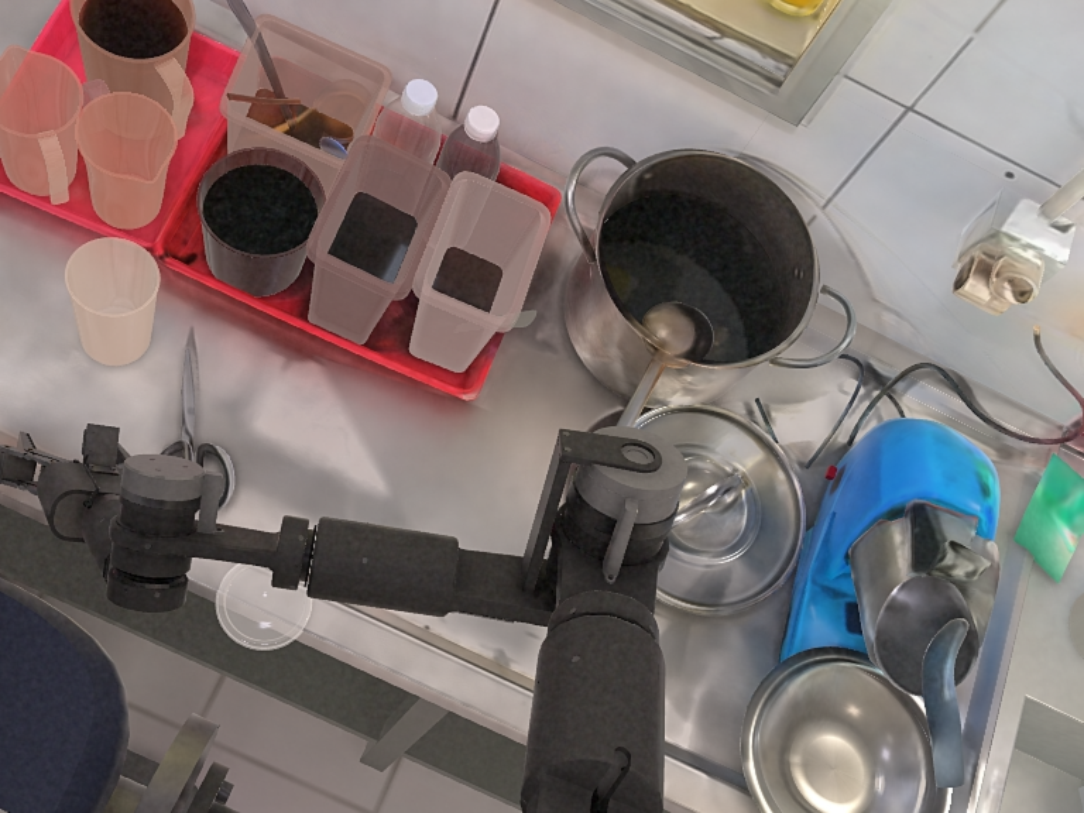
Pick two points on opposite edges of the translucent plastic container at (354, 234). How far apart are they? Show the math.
Physical size ~ 10.5 cm
Opposite edges: (317, 217), (419, 264)
Size in pixels = sqrt((419 - 317)**2 + (264 - 217)**2) = 112 px
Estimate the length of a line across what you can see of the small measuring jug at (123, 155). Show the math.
Physical size ~ 8.5 cm
Opposite edges: (77, 147), (169, 164)
Size in pixels = sqrt((169 - 77)**2 + (164 - 147)**2) = 94 px
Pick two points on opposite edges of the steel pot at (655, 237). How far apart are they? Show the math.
Physical size ~ 26.3 cm
Opposite edges: (569, 278), (820, 278)
Size in pixels = 820 - 569 = 251 px
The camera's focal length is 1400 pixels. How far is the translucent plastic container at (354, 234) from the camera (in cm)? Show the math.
Distance = focal length * physical size / size in pixels = 1400 * 10.5 / 112 = 131.2 cm
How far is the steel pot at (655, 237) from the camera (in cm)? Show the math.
Distance = focal length * physical size / size in pixels = 1400 * 26.3 / 251 = 146.7 cm
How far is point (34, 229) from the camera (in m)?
1.429
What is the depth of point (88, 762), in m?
0.627
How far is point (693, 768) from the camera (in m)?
1.380
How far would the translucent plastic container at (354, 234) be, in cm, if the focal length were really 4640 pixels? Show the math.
Distance = focal length * physical size / size in pixels = 4640 * 10.5 / 112 = 435.0 cm
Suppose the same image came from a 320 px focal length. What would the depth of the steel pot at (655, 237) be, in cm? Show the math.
Distance = focal length * physical size / size in pixels = 320 * 26.3 / 251 = 33.5 cm
